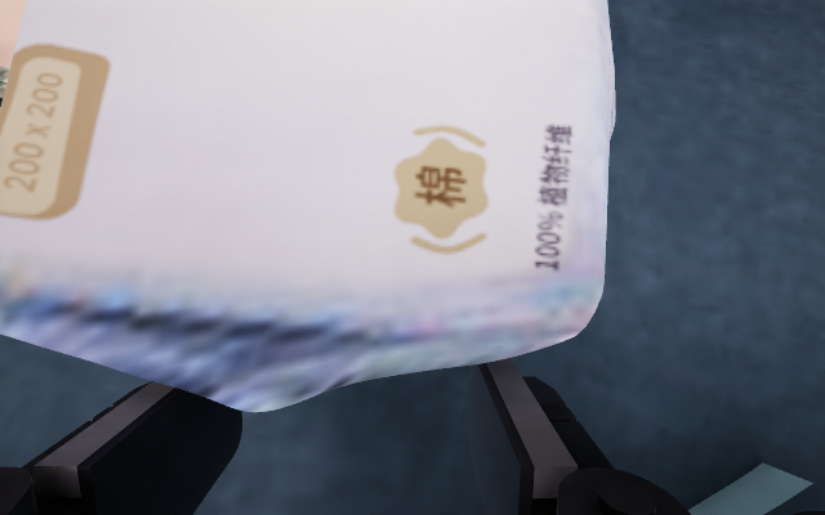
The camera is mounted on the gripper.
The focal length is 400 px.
- Estimate the sideways and vertical offset of the spot at (780, 475) from the gripper's line of sight.
- right by 5.2 inches, down by 1.9 inches
- Estimate the sideways and vertical offset of the spot at (779, 479) from the gripper's line of sight.
- right by 5.1 inches, down by 1.9 inches
- Estimate the sideways and vertical offset of the spot at (752, 488) from the gripper's line of sight.
- right by 4.9 inches, down by 2.1 inches
- how far do the fingers have to go forward to get to the spot at (779, 479)
- 1.6 inches
- How far forward of the tool tip is the spot at (752, 488), along the tool axis?
- 1.7 inches
